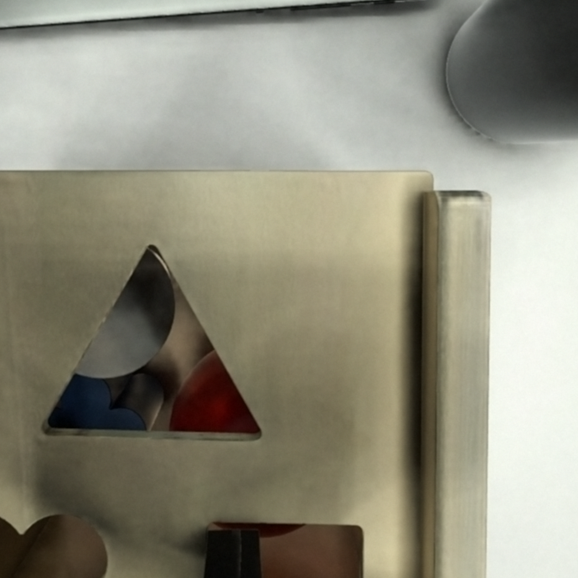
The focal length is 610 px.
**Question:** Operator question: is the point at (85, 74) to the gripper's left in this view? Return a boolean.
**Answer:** True

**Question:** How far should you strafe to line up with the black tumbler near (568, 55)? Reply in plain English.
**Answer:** Centering the tool tip on the black tumbler near (568, 55) calls for a sideways translation of 0.084 m to the right.

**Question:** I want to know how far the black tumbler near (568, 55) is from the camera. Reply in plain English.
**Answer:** From the lens, the black tumbler near (568, 55) is about 0.153 m away.

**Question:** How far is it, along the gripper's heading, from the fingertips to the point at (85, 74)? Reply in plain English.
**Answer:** Projected onto the approach axis, the distance from the fingertips to the point at (85, 74) comes to 0.135 m.

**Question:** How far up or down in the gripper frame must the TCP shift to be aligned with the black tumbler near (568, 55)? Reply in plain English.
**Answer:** The TCP, moving up or down in the tool frame to center on the black tumbler near (568, 55), needs to go 0.119 m up.

